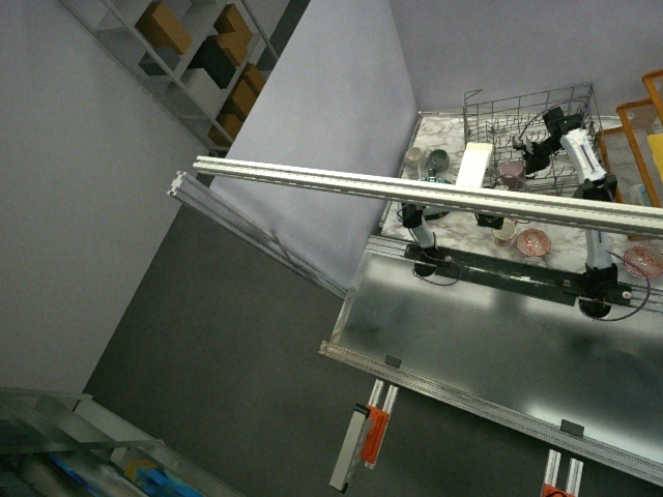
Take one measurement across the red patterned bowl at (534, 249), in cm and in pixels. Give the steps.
Physical size ~ 11.2 cm
Opposite edges: (533, 229), (533, 257)
Apparent size = 257 - 229 = 28 px
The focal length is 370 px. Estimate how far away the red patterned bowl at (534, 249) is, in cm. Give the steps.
Depth = focal length * physical size / apparent size = 370 * 11.2 / 28 = 148.0 cm
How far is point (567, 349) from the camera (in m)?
1.271
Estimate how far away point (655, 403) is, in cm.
113.1
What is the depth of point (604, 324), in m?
1.262
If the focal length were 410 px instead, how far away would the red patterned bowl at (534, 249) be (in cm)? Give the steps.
Depth = focal length * physical size / apparent size = 410 * 11.2 / 28 = 164.0 cm
